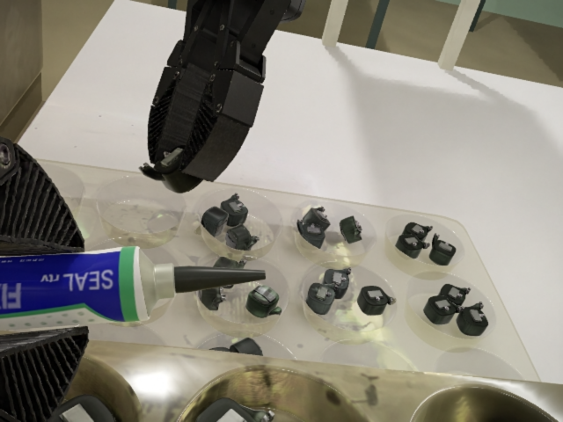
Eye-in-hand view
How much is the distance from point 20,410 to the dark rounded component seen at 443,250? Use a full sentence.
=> Point 20,410 and the dark rounded component seen at 443,250 are 68.5 cm apart.
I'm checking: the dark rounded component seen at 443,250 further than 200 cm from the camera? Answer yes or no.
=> no
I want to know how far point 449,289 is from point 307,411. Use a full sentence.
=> The real-world distance between point 449,289 and point 307,411 is approximately 42.3 cm.
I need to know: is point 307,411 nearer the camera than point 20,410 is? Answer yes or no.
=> no
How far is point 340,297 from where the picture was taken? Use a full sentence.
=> The distance from the camera to point 340,297 is 68.1 cm.
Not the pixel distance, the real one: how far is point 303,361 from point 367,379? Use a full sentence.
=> The Euclidean distance from point 303,361 to point 367,379 measures 3.6 cm.
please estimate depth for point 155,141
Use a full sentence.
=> Point 155,141 has a depth from the camera of 41.7 cm.
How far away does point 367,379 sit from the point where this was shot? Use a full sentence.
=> Seen from the camera, point 367,379 lies at a depth of 32.9 cm.
